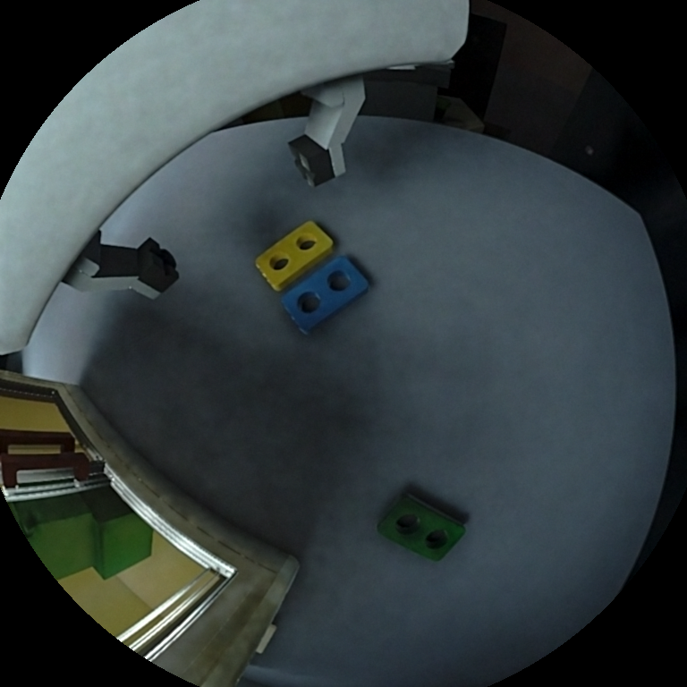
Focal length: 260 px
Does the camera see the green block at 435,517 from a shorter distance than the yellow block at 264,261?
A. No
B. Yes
B
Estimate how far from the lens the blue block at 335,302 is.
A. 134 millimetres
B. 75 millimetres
A
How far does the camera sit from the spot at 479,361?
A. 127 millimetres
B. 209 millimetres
A
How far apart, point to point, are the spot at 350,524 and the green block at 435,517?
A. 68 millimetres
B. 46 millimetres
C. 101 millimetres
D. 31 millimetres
B
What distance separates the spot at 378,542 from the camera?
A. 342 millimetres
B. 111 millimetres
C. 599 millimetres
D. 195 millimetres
B
